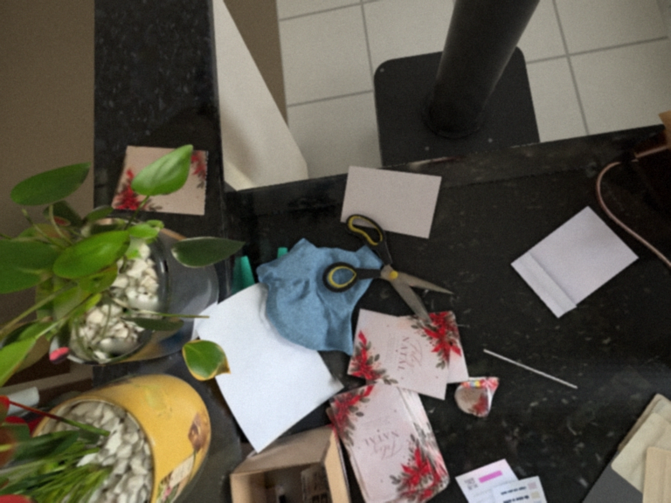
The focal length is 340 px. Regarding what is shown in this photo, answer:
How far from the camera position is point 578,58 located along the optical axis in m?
1.470

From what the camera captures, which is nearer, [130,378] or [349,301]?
[130,378]

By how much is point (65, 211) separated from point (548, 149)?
0.661 m

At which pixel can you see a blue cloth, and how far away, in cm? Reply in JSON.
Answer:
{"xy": [294, 316], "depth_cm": 50.8}

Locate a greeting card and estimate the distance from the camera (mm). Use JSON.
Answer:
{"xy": [439, 319], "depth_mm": 532}

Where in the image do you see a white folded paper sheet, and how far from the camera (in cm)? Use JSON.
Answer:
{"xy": [589, 242], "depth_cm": 52.2}

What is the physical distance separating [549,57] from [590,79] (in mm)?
189

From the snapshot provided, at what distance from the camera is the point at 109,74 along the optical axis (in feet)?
1.922

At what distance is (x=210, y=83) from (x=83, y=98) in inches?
67.39

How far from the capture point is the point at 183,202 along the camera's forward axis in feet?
1.731

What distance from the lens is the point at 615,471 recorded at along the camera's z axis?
18.47 inches

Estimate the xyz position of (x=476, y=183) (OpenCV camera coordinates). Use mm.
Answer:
(231, -111, 559)

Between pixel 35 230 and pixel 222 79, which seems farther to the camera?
pixel 222 79

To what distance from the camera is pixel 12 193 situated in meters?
0.274

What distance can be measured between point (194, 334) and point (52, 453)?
191 mm

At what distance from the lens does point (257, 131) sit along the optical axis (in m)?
0.843

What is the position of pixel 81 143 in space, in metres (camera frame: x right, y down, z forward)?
(-1.278, -0.543, 1.723)

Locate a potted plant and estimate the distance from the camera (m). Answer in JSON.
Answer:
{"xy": [132, 270], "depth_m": 0.386}

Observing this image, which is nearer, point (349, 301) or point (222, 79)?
point (349, 301)

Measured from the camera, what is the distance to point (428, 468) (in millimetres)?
483

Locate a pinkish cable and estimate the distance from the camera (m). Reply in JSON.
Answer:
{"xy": [598, 193], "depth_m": 0.532}

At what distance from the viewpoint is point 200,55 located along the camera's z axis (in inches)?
22.38
